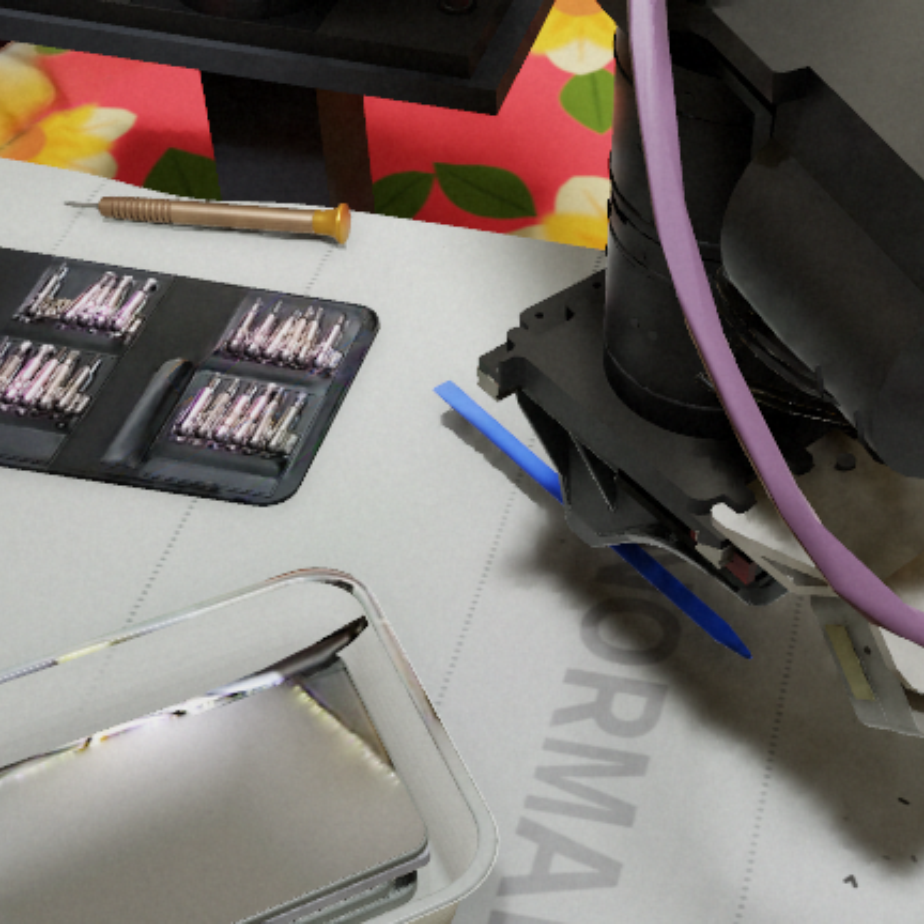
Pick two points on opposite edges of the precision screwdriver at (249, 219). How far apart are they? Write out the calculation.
Physical size ≈ 9.5 cm
Edges: (100, 215), (350, 223)
Apparent size = √((350 - 100)² + (223 - 215)²) = 250 px
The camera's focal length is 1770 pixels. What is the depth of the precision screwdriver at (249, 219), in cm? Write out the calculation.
Depth = focal length · physical size / apparent size = 1770 · 9.5 / 250 = 67.3 cm
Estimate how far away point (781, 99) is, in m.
0.333
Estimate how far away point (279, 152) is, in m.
0.781
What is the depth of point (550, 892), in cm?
46.7
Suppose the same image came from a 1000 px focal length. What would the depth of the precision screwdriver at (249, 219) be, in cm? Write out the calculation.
Depth = focal length · physical size / apparent size = 1000 · 9.5 / 250 = 38.0 cm
